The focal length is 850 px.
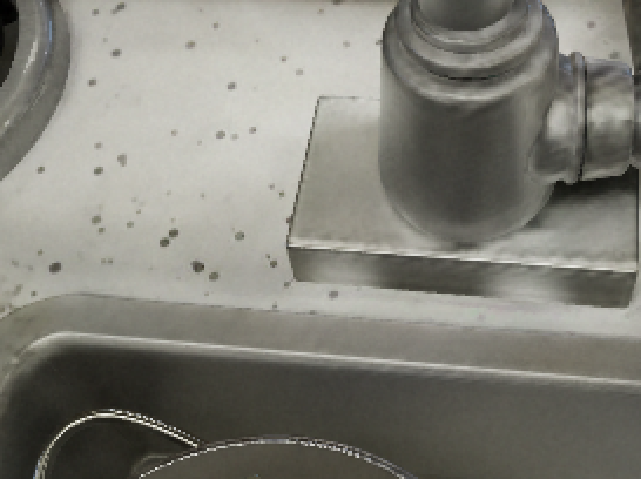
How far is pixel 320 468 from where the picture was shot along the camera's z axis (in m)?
0.222

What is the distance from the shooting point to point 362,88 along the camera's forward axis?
267 mm

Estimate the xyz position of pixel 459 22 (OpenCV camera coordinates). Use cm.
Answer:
(2.7, -4.2, 16.7)

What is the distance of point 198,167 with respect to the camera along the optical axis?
0.851 feet

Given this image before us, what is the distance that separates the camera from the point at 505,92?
0.558ft

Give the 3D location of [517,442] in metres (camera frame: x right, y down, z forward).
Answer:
(0.057, 0.058, 0.234)

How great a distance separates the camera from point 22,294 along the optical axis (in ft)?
0.803

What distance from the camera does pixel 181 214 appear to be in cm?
25.1

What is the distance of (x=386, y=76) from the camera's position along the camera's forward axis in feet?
0.604

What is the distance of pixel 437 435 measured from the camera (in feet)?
0.786

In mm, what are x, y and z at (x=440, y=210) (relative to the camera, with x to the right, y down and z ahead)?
(29, -7, 199)

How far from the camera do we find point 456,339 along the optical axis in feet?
0.703
